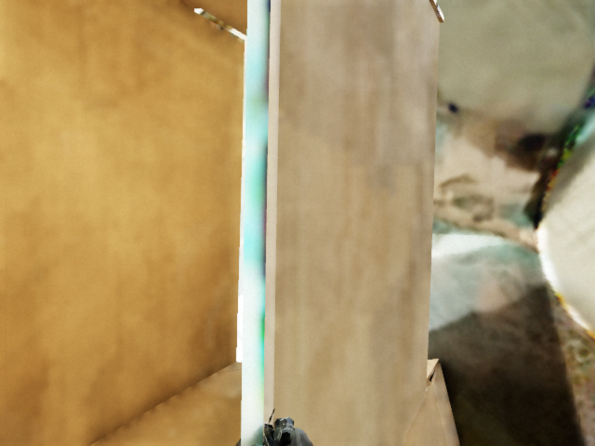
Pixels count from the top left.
The camera depth at the spot at pixel (575, 238) is 52.4 centimetres.
The spot at pixel (420, 282) and the spot at pixel (530, 332) differ in depth, and the closer of them is the spot at pixel (420, 282).
Given the spot at pixel (356, 35) and the spot at pixel (173, 234), the farther one from the lens is the spot at pixel (173, 234).
Along the camera's viewing axis, the spot at pixel (111, 61) is 29.9 centimetres out.
The depth of the spot at pixel (140, 218) is 32.7 centimetres.
